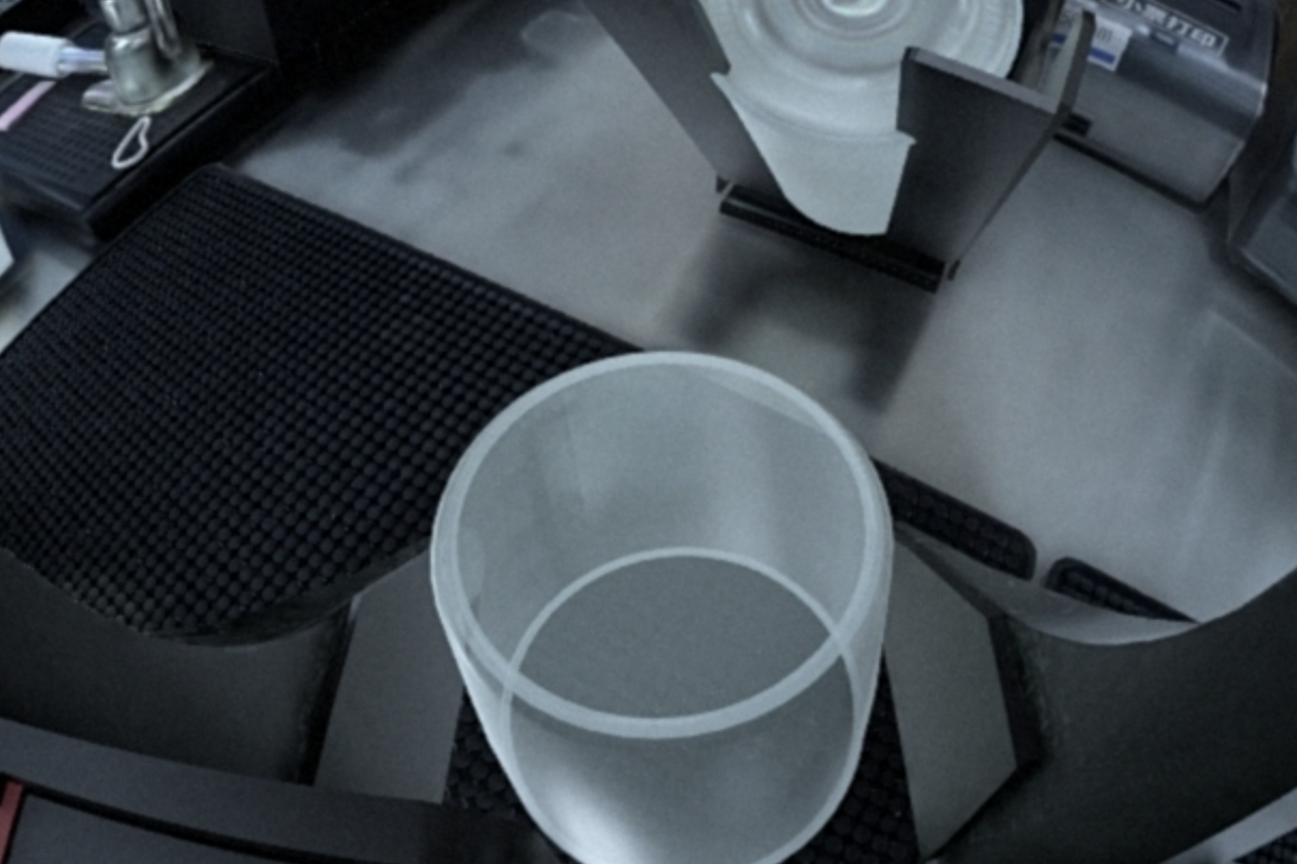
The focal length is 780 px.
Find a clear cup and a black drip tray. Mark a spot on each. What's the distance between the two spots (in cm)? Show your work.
Clear cup: at (674, 517), depth: about 10.6 cm
Black drip tray: at (73, 161), depth: about 34.2 cm
Gap across the image: about 38.7 cm
Depth gap = 34.2 - 10.6 = 23.6 cm
Distance = sqrt(gap across the image^2 + depth gap^2) = sqrt(38.7^2 + 23.6^2) = 45.3 cm
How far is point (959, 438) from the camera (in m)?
0.285
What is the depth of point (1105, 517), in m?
0.267
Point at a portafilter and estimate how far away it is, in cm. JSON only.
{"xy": [121, 61], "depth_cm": 33.4}
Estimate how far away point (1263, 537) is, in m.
0.263
